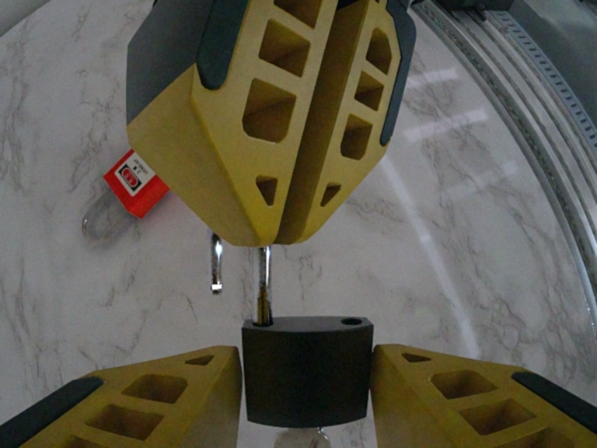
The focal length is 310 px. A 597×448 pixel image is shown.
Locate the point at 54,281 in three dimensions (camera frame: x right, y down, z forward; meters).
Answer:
(-0.191, 0.045, 0.185)

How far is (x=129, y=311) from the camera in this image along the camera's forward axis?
0.597ft

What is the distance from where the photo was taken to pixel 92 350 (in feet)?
0.569

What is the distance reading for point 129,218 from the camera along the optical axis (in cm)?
19.8

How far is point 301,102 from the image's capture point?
0.055 metres

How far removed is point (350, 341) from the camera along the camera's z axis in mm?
67

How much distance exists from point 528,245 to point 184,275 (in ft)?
0.850

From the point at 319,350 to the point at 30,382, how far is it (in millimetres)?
268

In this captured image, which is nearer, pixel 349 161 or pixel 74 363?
pixel 349 161

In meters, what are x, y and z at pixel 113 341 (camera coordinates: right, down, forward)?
(-0.129, 0.082, 0.176)

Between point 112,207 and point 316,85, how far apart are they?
0.198 meters

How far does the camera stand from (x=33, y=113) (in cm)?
22.6

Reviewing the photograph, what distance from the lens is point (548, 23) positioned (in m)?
0.284

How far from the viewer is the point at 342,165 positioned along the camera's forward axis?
0.228ft

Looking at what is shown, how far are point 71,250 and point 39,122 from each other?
0.156 m

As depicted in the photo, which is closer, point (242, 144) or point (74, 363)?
point (242, 144)

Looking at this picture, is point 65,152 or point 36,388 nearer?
point 36,388
